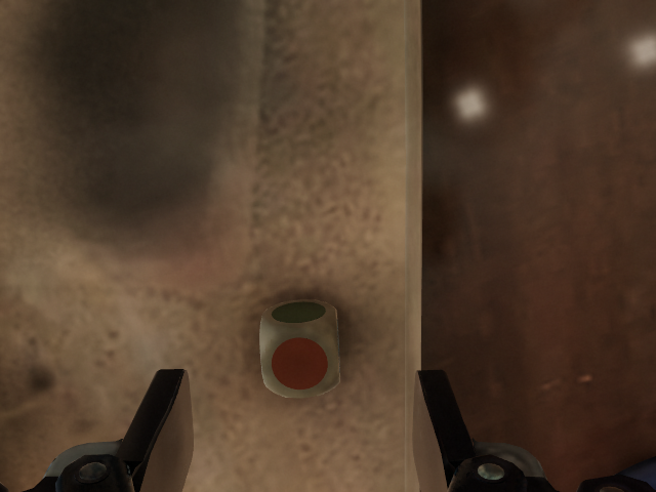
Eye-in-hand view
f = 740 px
Operator: How far does the colour die lie from the point of view of this shot in inches?
Robot: 7.6 inches
Operator: How wide does the hand have to open to take the colour die in inches?
Robot: 0.8 inches
